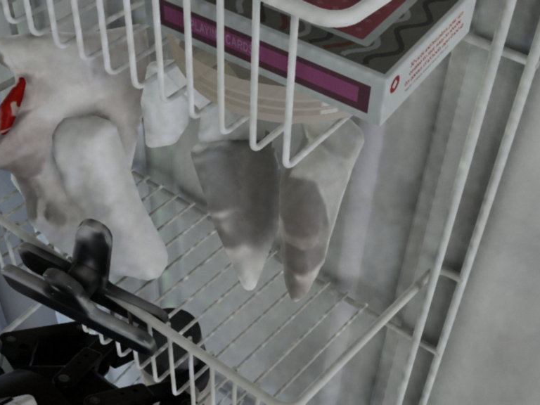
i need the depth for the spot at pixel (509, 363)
About 16.5 inches.
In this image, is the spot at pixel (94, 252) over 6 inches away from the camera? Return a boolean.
True
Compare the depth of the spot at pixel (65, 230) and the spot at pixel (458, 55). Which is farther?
The spot at pixel (65, 230).
